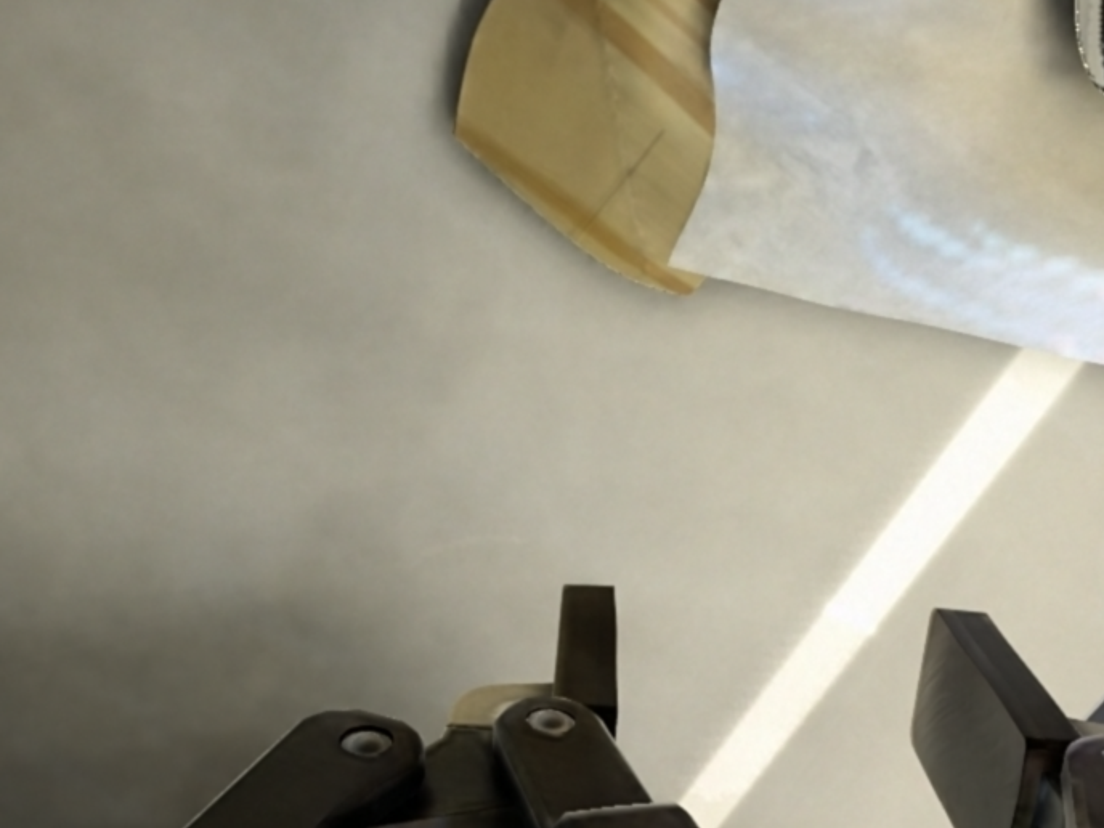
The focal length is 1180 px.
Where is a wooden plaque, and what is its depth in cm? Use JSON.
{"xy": [626, 135], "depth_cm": 23.0}
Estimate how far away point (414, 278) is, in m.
0.25
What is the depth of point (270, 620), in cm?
29.4
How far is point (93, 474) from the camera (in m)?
0.28
